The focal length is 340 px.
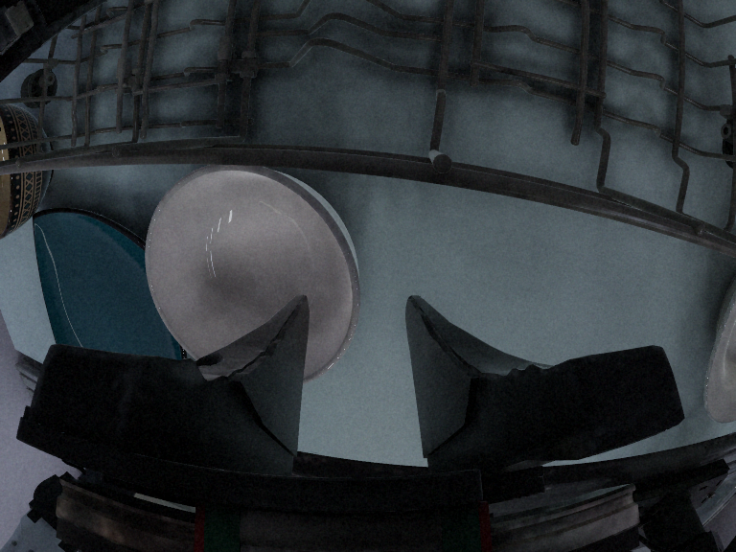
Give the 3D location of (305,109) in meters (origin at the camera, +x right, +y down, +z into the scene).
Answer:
(-0.033, -0.087, 0.162)

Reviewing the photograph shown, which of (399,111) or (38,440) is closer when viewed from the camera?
(38,440)

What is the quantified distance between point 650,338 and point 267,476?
25.6cm

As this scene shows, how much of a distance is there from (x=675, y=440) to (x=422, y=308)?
32.4 centimetres

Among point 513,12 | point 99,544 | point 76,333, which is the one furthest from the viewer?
point 76,333

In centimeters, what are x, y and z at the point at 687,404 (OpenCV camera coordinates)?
(28.2, 11.4, 19.2)

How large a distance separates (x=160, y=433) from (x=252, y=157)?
0.069 meters

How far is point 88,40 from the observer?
153mm

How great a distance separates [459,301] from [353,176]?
0.296 feet

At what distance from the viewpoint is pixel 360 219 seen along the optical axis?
18.0 cm

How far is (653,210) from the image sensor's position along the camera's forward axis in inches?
3.55

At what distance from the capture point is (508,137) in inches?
6.02

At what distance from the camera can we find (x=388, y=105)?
156mm

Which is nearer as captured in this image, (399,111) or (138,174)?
(399,111)

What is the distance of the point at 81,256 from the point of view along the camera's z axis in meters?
0.211

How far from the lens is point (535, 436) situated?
4.4 cm

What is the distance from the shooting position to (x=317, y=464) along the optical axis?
10.86 inches
